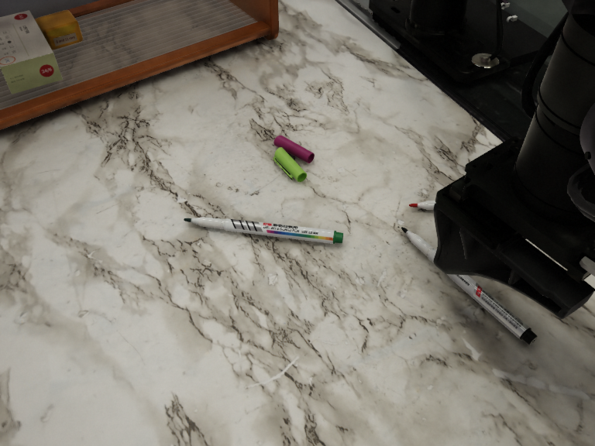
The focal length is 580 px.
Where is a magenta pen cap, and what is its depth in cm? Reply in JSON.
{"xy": [301, 153], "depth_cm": 54.9}
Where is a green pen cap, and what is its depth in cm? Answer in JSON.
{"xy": [287, 162], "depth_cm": 53.8}
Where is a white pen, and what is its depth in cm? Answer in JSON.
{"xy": [503, 315], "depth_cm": 42.1}
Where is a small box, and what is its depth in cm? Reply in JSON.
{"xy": [39, 63], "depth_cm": 60.0}
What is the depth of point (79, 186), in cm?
53.5
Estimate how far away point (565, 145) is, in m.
0.286
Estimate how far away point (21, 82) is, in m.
0.603
